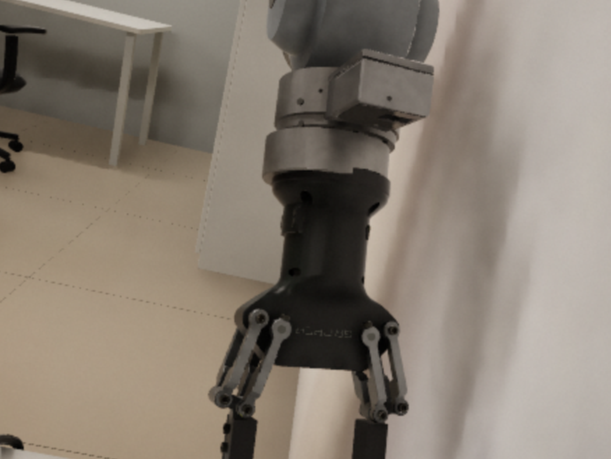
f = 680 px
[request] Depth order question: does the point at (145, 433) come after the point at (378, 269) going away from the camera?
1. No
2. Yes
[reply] 2
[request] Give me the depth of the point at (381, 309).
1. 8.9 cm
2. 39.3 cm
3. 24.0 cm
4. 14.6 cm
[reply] 2
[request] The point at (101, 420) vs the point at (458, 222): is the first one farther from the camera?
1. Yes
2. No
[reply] 1
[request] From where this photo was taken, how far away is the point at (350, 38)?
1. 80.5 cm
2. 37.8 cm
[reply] 2
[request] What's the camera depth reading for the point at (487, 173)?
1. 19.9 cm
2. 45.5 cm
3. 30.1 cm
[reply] 2
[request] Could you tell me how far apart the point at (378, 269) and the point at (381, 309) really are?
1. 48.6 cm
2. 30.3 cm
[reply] 1
